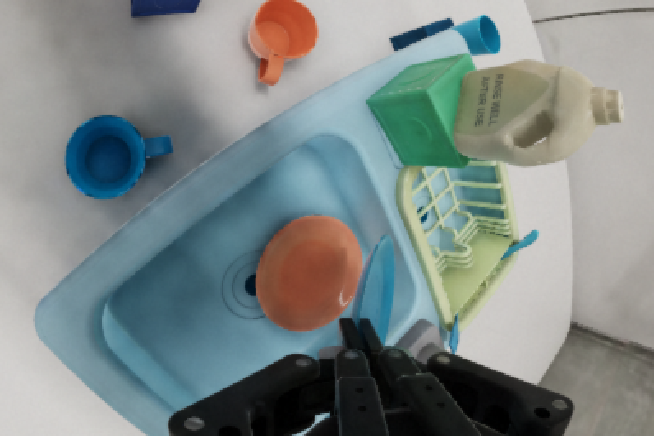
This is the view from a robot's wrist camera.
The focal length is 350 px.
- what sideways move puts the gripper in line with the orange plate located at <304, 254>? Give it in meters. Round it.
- 0.02 m to the left
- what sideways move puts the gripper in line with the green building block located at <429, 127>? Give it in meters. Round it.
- 0.05 m to the right
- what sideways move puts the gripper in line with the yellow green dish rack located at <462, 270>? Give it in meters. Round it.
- 0.14 m to the right
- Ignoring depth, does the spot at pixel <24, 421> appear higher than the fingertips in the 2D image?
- no
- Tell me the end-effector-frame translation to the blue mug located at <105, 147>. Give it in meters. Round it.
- 0.17 m to the left, 0.11 m up, 0.08 m forward
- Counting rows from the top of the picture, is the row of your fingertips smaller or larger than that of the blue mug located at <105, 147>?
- larger
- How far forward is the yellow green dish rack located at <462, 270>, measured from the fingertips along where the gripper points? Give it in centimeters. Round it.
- ~16 cm
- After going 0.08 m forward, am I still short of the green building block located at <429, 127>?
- no
